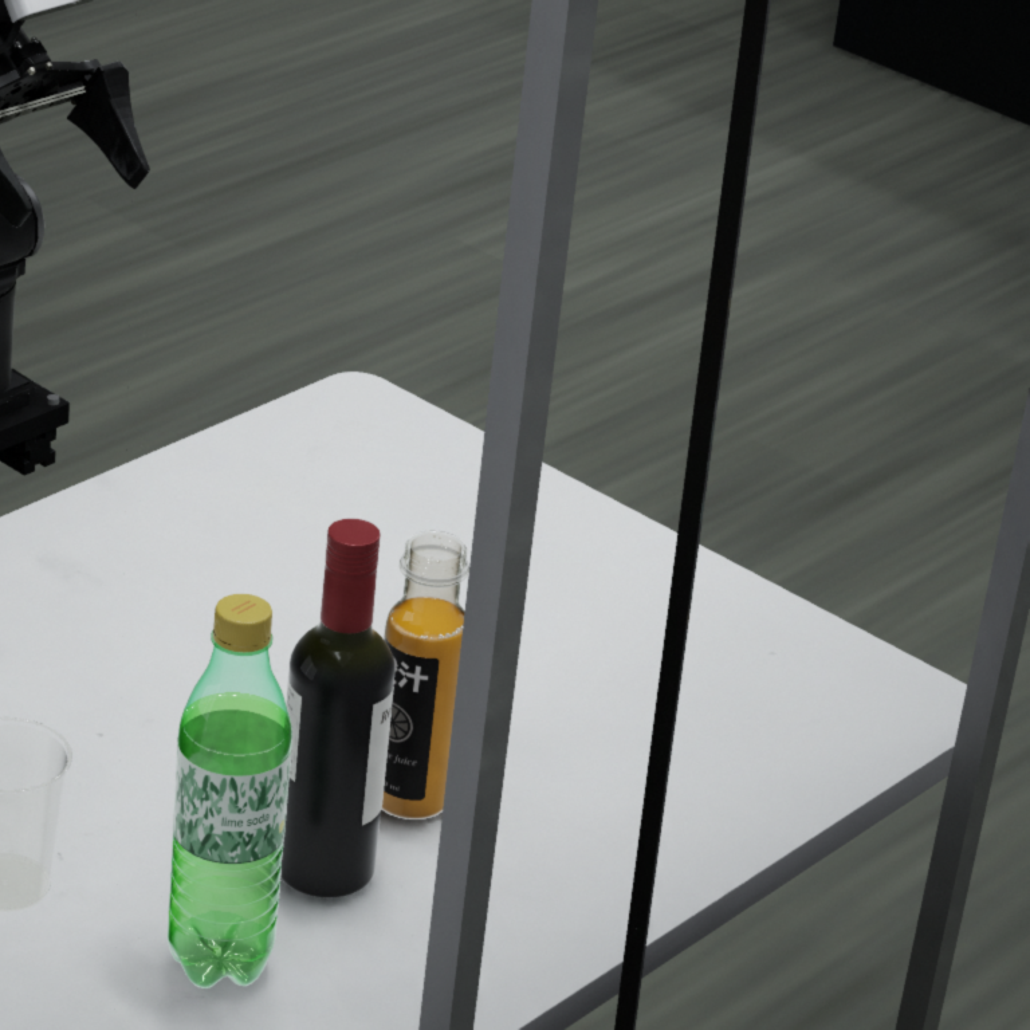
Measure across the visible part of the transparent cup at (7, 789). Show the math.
Physical size ≈ 11.1 cm
Edges: (7, 717), (7, 911)
Size in the image = 911 − 717 = 194 px
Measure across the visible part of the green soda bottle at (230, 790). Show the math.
Physical size ≈ 6.1 cm
Edges: (175, 788), (288, 794)
Size in the image = √((288 − 175)² + (794 − 788)²) = 113 px
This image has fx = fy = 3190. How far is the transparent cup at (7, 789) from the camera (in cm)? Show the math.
Distance from the camera = focal length × physical size / size in the image = 3190 × 11.1 / 194 = 182.5 cm
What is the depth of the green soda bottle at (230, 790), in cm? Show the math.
Distance from the camera = focal length × physical size / size in the image = 3190 × 6.1 / 113 = 172.2 cm
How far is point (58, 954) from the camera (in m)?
1.808
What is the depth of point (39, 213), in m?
2.208
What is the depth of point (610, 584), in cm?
219.3
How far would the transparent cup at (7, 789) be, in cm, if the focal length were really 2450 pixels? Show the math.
Distance from the camera = focal length × physical size / size in the image = 2450 × 11.1 / 194 = 140.2 cm
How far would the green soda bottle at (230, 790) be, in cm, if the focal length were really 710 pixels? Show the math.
Distance from the camera = focal length × physical size / size in the image = 710 × 6.1 / 113 = 38.3 cm
